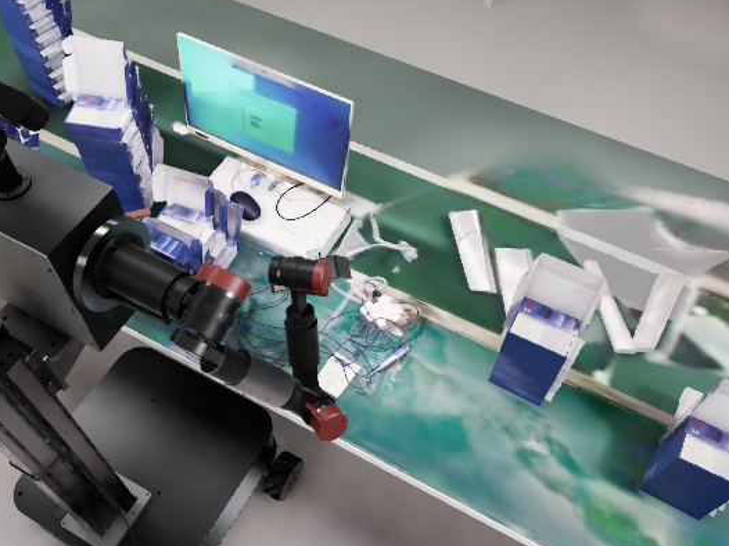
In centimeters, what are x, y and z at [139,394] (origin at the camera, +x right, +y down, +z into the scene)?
(-68.5, 36.8, 212.3)

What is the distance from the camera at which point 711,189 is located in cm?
209.8

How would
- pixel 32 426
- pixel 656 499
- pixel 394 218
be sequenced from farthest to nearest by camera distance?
pixel 394 218 > pixel 656 499 > pixel 32 426

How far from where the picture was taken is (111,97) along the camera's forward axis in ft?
5.86

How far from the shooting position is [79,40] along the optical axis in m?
1.69

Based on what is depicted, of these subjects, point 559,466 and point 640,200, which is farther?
point 640,200

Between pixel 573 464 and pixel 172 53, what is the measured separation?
5.879ft

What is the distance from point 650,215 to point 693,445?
814 mm

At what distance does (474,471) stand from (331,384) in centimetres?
38.8

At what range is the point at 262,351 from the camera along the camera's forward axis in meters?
1.74

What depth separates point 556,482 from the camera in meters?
1.57

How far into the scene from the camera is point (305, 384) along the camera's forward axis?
1.32m

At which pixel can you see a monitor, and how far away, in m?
[232,100], 1.834 m

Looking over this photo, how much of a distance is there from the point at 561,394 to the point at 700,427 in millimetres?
334

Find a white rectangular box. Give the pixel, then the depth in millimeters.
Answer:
(283, 241), 1866 millimeters

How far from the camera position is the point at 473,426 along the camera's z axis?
5.396ft

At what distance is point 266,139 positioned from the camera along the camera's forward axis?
186.4cm

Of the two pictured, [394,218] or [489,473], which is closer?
[489,473]

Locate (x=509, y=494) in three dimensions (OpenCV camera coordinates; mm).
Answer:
(320, 489, 1555)
